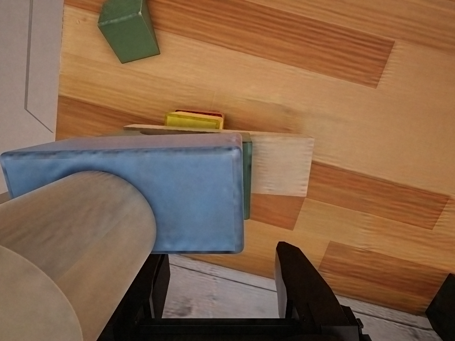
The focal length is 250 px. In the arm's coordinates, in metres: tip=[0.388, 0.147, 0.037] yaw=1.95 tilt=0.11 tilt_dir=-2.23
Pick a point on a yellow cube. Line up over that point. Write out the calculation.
Yellow cube: at (176, 117)
Spot straight below the gripper: (229, 199)
Offset right in the picture ≈ -0.026 m
Offset up in the picture ≈ 0.067 m
Picture right, in the arm's axes = (cos(yaw), sin(yaw)) = (cos(1.95), sin(1.95)) = (-0.370, 0.929)
Picture up, in the arm's axes = (-sin(yaw), cos(yaw)) = (-0.929, -0.370)
Move = offset right × picture right + offset up × picture up = -0.026 × (-0.370, 0.929) + 0.067 × (-0.929, -0.370) = (-0.053, -0.049) m
Goal = tip + move = (0.388, 0.147) + (-0.053, -0.049) = (0.335, 0.098) m
Distance to move = √((-0.053)² + (-0.049)²) = 0.072 m
Lined up before moving (within 0.02 m)? 0.072 ≥ 0.02, so no
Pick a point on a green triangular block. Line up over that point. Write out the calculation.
Green triangular block: at (129, 30)
Spot straight below the gripper: (229, 199)
Offset right in the picture ≈ -0.064 m
Offset up in the picture ≈ 0.119 m
Picture right, in the arm's axes = (cos(yaw), sin(yaw)) = (cos(1.95), sin(1.95)) = (-0.370, 0.929)
Picture up, in the arm's axes = (-sin(yaw), cos(yaw)) = (-0.929, -0.370)
Move = offset right × picture right + offset up × picture up = -0.064 × (-0.370, 0.929) + 0.119 × (-0.929, -0.370) = (-0.087, -0.103) m
Goal = tip + move = (0.388, 0.147) + (-0.087, -0.103) = (0.301, 0.044) m
Distance to move = √((-0.087)² + (-0.103)²) = 0.135 m
Lined up before moving (within 0.02 m)? 0.135 ≥ 0.02, so no
